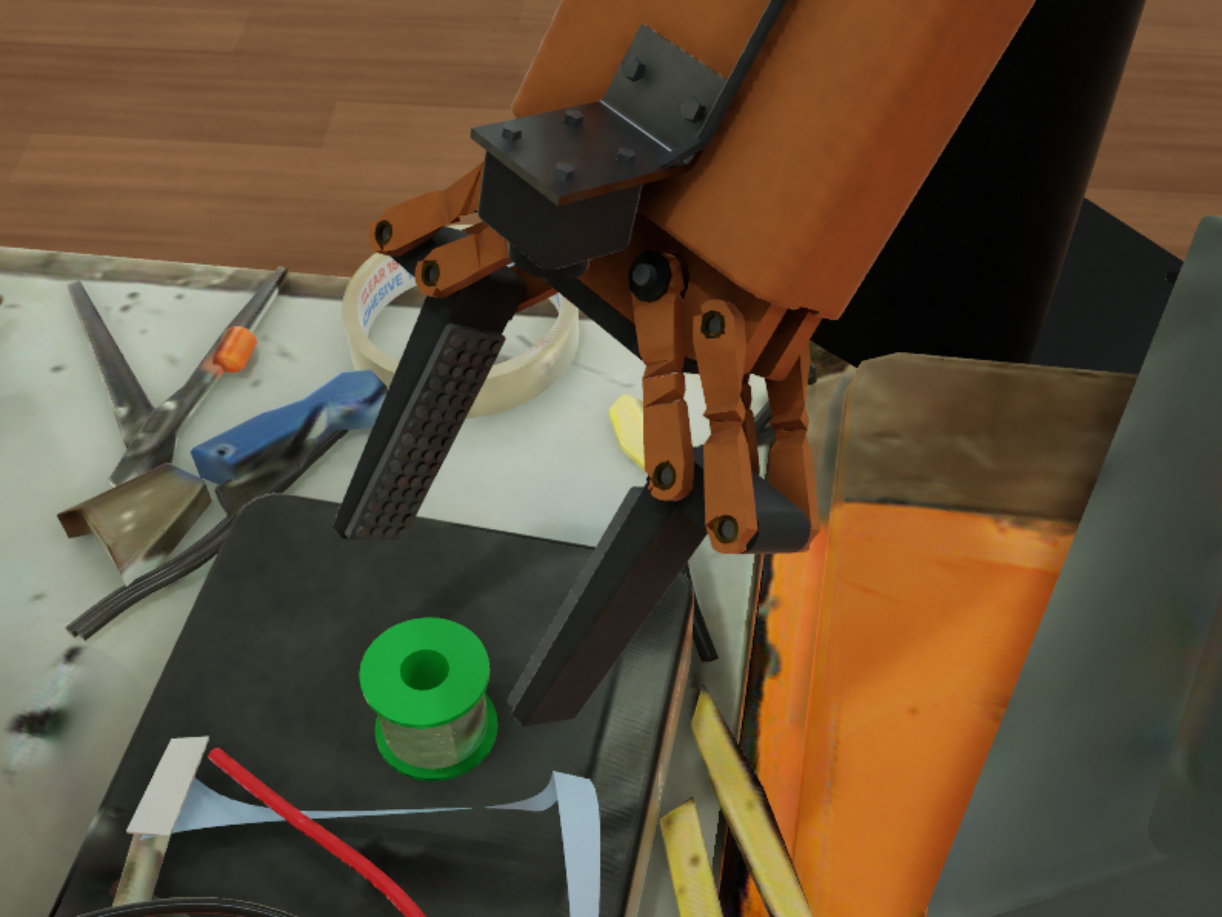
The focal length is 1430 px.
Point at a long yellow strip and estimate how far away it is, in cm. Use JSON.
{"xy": [736, 785], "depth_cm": 42.8}
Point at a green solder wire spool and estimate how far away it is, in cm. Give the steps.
Location: (431, 668)
Edge pixels: (417, 618), (440, 780)
Size in the image = √((440 - 417)² + (780 - 618)²) = 164 px
Actual size ≈ 4.4 cm
Distance from the camera = focal length · actual size / size in the image = 1430 · 4.4 / 164 = 38.4 cm
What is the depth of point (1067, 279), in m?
1.033
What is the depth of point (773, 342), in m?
0.307
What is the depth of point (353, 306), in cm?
52.0
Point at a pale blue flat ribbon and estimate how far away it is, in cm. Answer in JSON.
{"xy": [582, 817], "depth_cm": 32.0}
